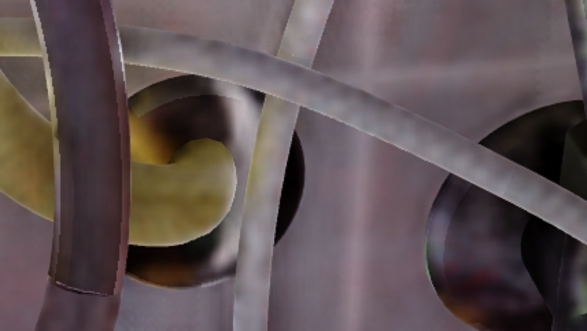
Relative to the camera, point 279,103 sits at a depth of 555 millimetres.
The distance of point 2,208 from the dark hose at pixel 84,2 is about 93 millimetres.
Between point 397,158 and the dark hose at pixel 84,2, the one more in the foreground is the dark hose at pixel 84,2.
